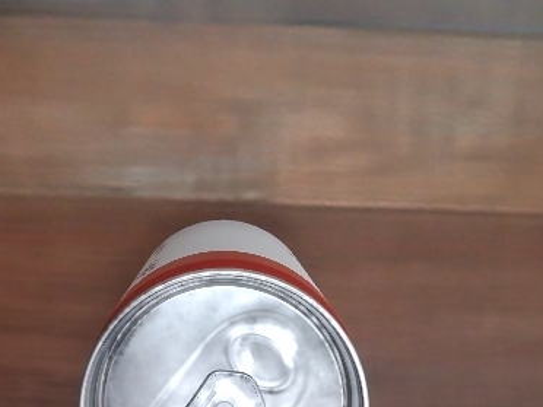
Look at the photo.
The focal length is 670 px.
<question>Point (91, 174) and point (172, 366): which of them is farther from the lens?</question>
<answer>point (91, 174)</answer>
<question>What is the Euclidean distance between point (447, 69) and point (285, 393)? Measure in centimeters. Digits only.</question>
<answer>12.4</answer>
<question>What's the z-distance of point (285, 393) from the camera? Measure in centimeters. Digits only.</question>
<answer>12.3</answer>
<question>Please tell me the depth of point (444, 311) as seen from the camera. Measure in centimeters. Digits only.</question>
<answer>21.3</answer>
<question>what depth is point (62, 326) at
Measure in centimeters. Digits only.</question>
<answer>20.5</answer>
